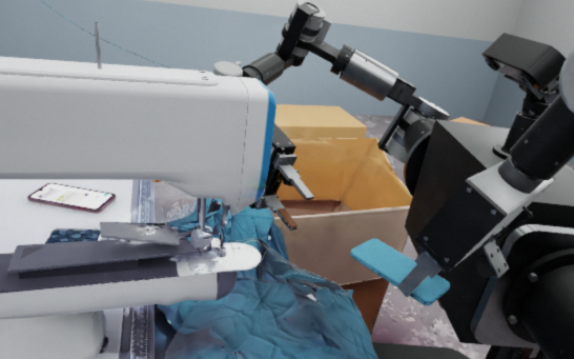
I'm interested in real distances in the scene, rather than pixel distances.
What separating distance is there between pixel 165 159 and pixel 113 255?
154 millimetres

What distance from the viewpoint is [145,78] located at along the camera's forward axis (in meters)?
0.432

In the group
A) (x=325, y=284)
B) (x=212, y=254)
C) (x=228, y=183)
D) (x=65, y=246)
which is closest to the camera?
(x=228, y=183)

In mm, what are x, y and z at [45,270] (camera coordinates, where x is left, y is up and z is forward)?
(286, -107, 507)

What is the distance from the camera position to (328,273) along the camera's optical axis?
123.4 centimetres

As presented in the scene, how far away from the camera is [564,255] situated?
0.497 metres

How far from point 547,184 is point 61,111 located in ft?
1.589

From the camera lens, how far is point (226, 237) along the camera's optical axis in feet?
3.348

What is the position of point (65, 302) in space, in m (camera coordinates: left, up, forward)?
(0.265, -0.148, 0.512)

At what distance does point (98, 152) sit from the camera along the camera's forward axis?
440mm

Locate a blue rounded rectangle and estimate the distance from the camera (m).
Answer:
[387,265], 0.513 m

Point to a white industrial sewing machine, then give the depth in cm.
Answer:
(190, 138), 46.0 cm

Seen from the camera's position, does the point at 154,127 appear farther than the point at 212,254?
No

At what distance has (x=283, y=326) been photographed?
0.685m

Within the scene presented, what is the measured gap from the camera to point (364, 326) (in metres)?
0.752

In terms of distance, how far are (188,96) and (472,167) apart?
0.452m

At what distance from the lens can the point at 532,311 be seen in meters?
0.504

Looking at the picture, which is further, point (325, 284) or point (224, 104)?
point (325, 284)

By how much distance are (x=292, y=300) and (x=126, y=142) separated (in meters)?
0.427

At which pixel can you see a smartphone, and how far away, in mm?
(86, 197), 927 mm
